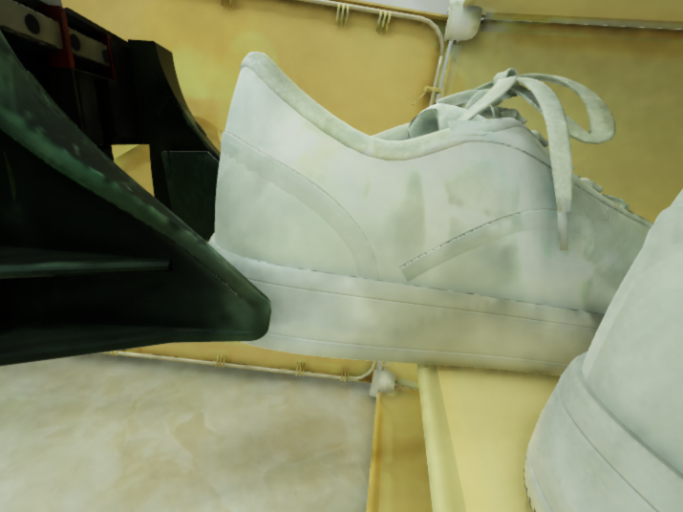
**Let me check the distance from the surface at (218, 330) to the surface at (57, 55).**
12.4 cm.

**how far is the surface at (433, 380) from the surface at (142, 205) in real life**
11.7 cm.

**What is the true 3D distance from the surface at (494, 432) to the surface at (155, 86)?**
21.0 cm.

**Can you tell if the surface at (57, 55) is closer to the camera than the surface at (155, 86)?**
Yes.

